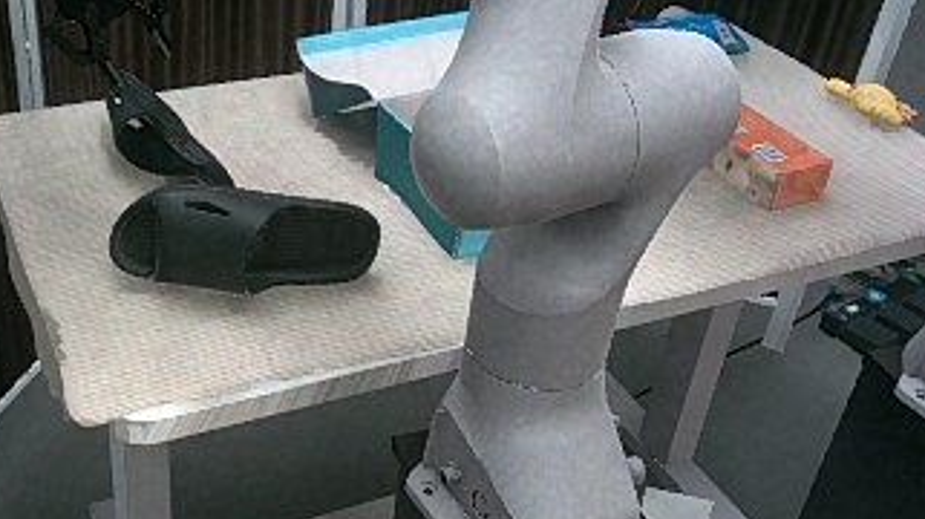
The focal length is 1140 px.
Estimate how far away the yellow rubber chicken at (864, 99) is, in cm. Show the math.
Physical span ≈ 12.9 cm
Endpoints: (824, 89), (916, 112)
Span in the image = √((916 − 824)² + (112 − 89)²) = 95 px
Depth = focal length × physical span / span in the image = 1140 × 12.9 / 95 = 154.8 cm
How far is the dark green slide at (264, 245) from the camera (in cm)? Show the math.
Physical span ≈ 27.1 cm
Endpoints: (113, 225), (374, 260)
Span in the image = √((374 − 113)² + (260 − 225)²) = 263 px
Depth = focal length × physical span / span in the image = 1140 × 27.1 / 263 = 117.5 cm
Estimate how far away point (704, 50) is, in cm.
78.4
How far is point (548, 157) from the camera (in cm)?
70.7
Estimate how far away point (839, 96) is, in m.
1.619
